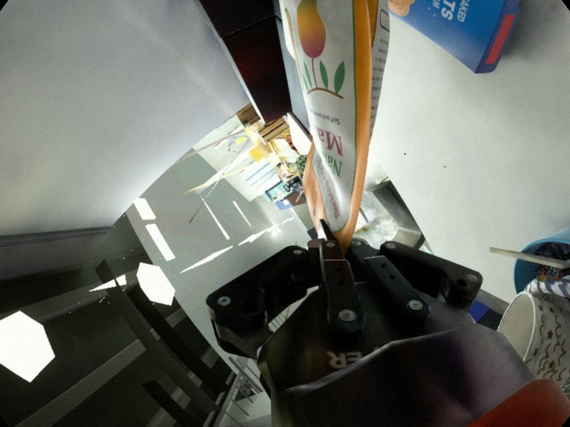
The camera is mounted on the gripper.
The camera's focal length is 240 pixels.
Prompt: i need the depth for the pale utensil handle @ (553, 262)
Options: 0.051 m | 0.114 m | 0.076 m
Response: 0.114 m

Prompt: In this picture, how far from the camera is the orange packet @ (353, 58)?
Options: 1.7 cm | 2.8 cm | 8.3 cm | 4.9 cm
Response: 8.3 cm

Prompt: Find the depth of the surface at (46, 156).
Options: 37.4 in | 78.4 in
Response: 37.4 in

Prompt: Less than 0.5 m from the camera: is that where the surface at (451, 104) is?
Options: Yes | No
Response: Yes

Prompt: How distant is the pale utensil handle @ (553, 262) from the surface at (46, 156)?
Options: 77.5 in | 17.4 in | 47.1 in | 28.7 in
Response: 77.5 in

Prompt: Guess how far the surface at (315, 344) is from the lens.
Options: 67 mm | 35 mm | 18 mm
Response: 67 mm

